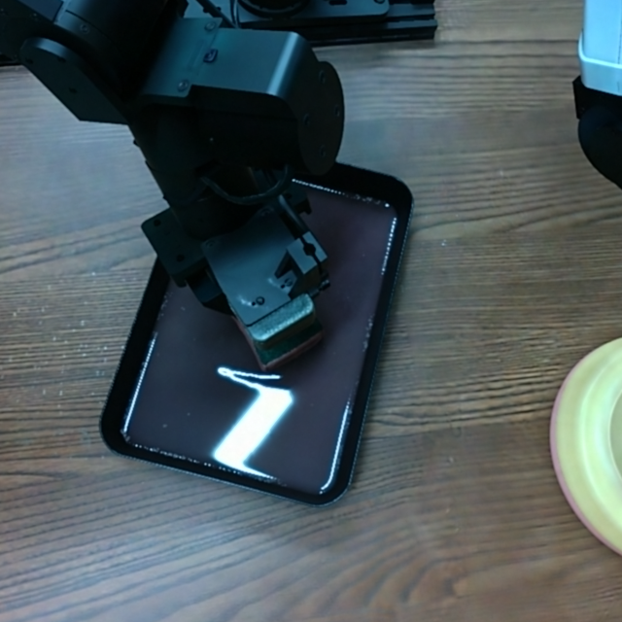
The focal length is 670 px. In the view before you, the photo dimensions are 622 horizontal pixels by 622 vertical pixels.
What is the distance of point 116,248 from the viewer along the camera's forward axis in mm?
561

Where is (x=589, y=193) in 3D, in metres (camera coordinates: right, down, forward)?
(0.251, -0.106, 0.596)

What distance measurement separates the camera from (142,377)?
525 mm

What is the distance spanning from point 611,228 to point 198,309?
1.210 feet

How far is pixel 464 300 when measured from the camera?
564mm

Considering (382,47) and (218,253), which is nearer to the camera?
(218,253)

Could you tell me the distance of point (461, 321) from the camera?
559mm

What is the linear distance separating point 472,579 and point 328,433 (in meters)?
0.152

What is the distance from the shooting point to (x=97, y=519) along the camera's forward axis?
19.88 inches

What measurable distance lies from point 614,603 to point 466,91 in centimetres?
44.7

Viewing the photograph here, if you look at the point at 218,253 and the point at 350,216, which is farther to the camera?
the point at 350,216

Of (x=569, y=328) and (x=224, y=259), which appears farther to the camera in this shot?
(x=569, y=328)

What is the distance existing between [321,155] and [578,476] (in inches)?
12.96

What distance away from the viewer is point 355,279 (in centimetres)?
55.4

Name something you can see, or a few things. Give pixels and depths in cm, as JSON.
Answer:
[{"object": "pink plate", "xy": [565, 491], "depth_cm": 52.3}]

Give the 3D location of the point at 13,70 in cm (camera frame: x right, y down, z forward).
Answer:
(-26.9, -21.8, 60.0)

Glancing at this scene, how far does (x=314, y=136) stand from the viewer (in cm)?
33.4

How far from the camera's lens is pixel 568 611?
0.504 metres
